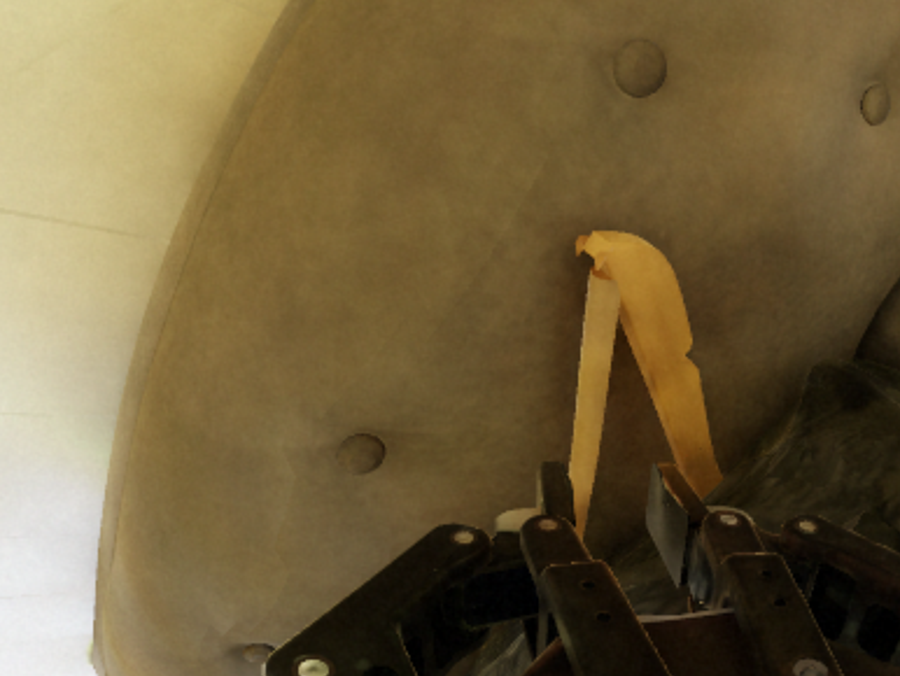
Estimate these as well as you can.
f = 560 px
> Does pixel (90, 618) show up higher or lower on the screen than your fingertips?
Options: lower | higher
lower
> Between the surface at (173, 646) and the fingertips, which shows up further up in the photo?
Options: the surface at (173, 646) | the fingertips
the fingertips
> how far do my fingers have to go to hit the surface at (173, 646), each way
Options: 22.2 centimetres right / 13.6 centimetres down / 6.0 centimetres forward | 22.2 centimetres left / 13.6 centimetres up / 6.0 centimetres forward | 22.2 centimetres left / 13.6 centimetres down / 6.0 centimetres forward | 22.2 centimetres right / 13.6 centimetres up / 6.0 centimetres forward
22.2 centimetres left / 13.6 centimetres down / 6.0 centimetres forward
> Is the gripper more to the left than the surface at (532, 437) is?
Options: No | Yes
No
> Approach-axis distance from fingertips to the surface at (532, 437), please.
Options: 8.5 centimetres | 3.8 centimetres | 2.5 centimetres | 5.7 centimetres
5.7 centimetres
